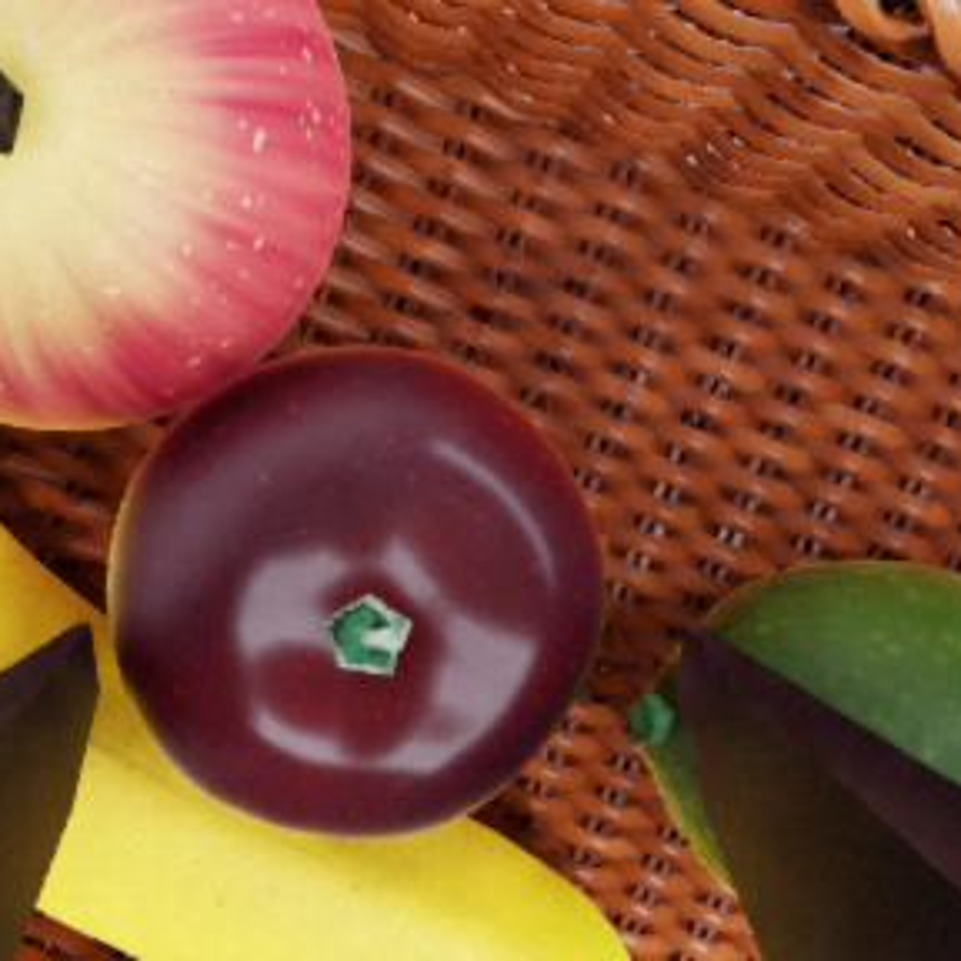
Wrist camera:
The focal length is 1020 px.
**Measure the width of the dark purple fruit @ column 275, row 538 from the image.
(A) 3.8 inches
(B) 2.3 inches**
(B)

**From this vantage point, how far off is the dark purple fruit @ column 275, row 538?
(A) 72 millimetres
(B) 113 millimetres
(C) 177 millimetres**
(B)

